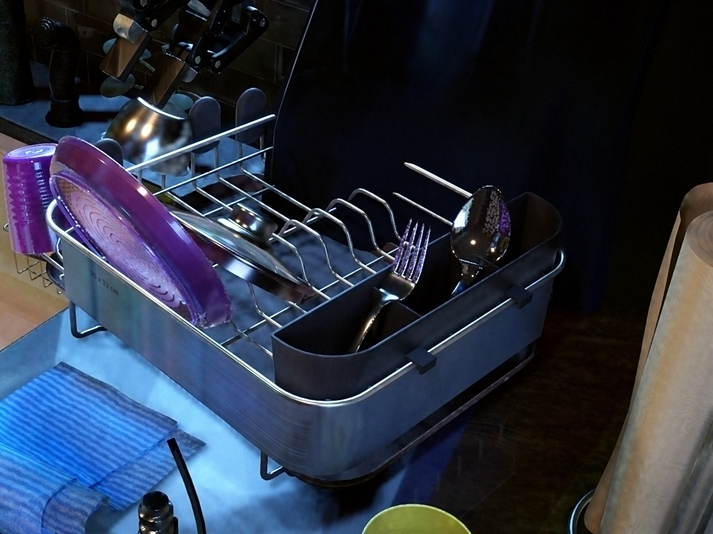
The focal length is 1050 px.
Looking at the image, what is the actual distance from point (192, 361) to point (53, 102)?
57.7 centimetres

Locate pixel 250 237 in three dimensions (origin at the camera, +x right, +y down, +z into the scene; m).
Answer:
(-0.089, -0.025, 0.884)

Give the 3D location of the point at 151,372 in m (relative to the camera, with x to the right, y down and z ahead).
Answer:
(-0.178, 0.092, 0.915)

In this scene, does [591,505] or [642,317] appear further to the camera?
[642,317]

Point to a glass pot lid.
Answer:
(231, 242)

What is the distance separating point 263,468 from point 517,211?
31.2 centimetres

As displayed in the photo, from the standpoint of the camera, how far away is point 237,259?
836 millimetres

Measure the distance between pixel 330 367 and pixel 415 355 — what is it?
0.080 meters

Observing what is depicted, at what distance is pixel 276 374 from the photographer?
0.738 m

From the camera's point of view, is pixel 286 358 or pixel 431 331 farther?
pixel 431 331

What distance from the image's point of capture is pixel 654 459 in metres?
0.689

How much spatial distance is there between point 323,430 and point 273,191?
40.6 centimetres

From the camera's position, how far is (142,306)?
0.817 m

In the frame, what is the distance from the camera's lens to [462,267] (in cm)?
83.9

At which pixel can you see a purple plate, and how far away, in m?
(92, 193), 0.725 m

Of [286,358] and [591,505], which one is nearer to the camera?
[286,358]

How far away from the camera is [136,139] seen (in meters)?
0.992

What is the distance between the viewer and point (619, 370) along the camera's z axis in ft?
3.181

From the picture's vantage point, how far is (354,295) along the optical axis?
778mm

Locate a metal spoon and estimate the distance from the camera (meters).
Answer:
(472, 226), 0.844 meters
